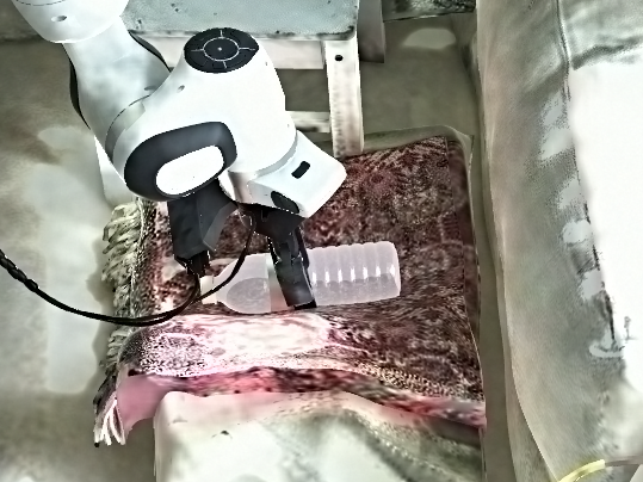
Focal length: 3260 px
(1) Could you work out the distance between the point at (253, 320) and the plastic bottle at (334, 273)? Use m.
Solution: 0.12 m
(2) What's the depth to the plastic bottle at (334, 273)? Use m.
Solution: 3.30 m
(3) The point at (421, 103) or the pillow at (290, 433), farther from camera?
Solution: The point at (421, 103)
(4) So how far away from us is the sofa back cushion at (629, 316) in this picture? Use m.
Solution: 2.91 m
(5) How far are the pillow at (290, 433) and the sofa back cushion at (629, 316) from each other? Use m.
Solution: 0.39 m
